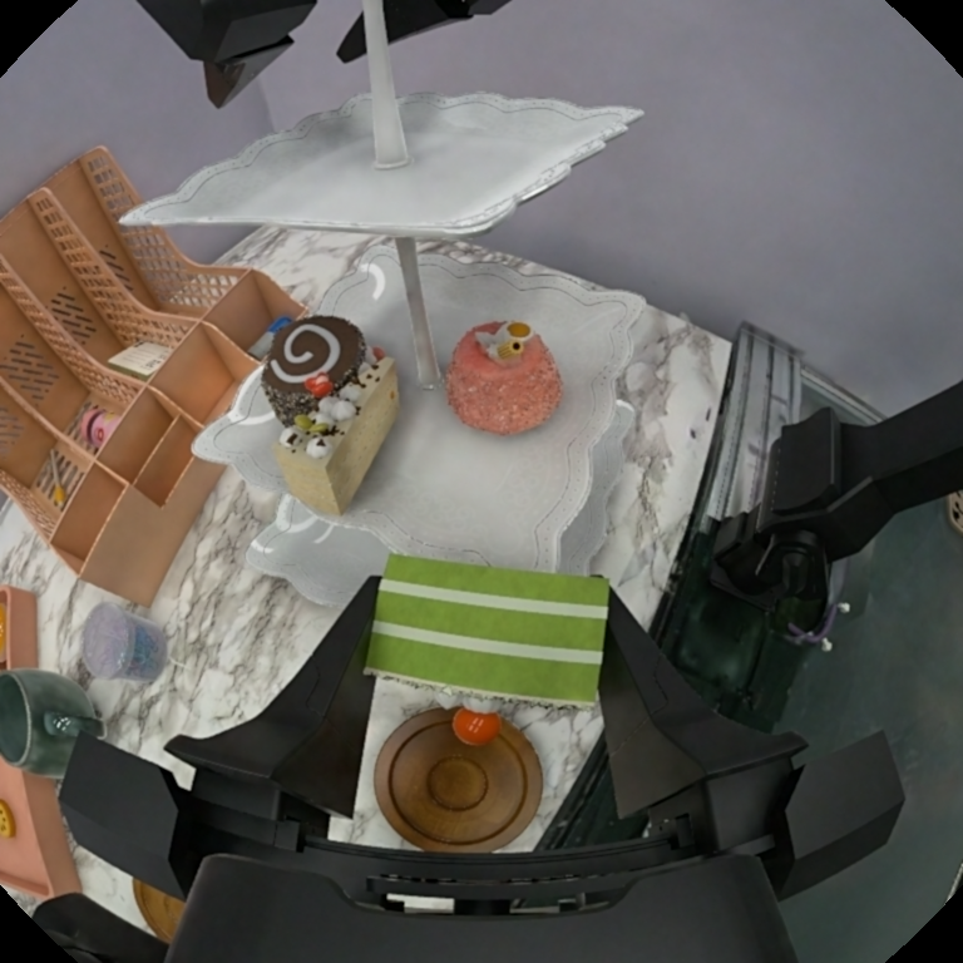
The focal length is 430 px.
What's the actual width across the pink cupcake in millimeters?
I'd estimate 56 mm.
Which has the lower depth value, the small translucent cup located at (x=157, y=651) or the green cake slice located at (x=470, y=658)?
The green cake slice is nearer the lens.
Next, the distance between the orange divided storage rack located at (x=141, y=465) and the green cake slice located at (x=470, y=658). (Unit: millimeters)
Looks like 373 mm.
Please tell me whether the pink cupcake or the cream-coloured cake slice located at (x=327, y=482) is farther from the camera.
the pink cupcake
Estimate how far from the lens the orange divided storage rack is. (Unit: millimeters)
The camera is 309 mm from the orange divided storage rack.
